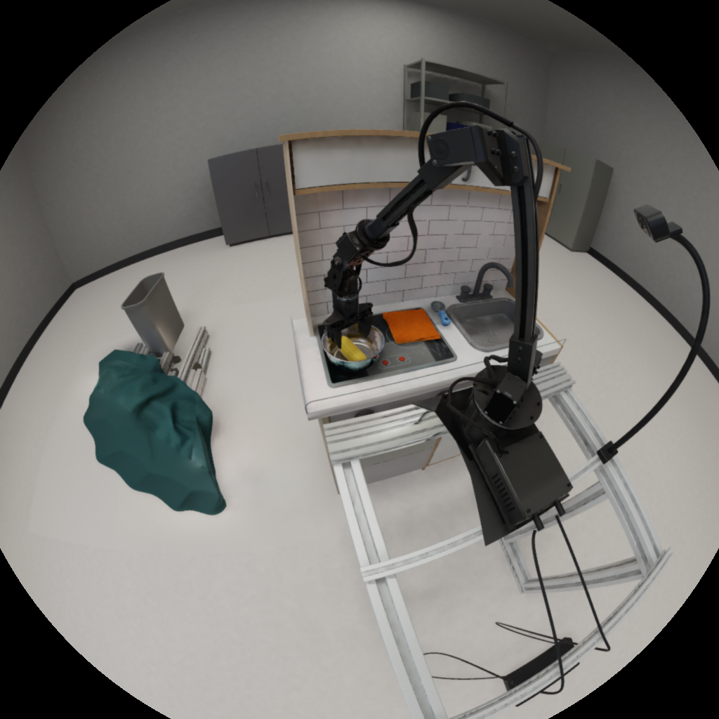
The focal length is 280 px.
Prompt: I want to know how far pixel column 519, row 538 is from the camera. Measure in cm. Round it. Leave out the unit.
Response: 61

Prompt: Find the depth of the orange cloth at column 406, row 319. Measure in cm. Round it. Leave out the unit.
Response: 64

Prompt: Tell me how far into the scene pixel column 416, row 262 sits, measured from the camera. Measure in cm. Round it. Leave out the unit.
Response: 64

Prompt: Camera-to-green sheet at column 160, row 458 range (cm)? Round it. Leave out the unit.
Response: 81

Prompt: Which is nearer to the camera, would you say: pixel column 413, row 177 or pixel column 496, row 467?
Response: pixel column 496, row 467

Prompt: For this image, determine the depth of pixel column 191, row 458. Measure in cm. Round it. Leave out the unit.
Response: 82

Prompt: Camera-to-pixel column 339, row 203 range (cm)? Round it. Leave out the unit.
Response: 49

